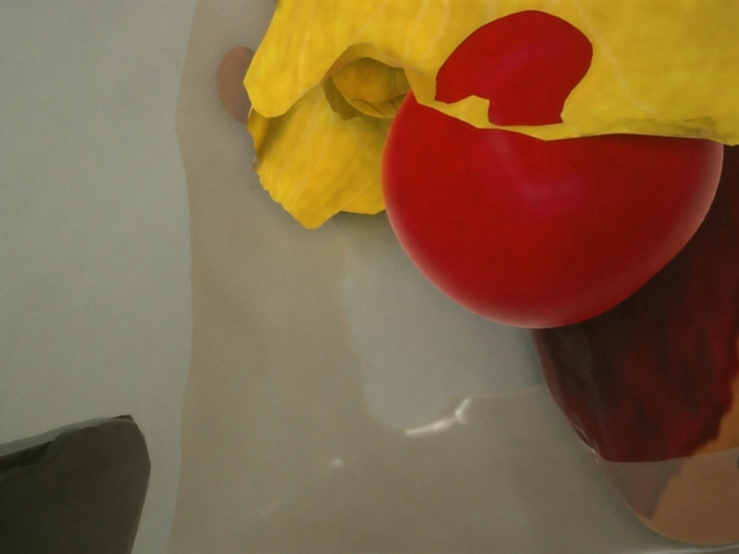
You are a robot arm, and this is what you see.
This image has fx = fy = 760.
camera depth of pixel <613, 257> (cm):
15
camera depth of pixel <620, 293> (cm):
16
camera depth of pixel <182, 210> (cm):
24
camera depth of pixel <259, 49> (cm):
19
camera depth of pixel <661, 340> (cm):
20
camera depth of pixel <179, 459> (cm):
21
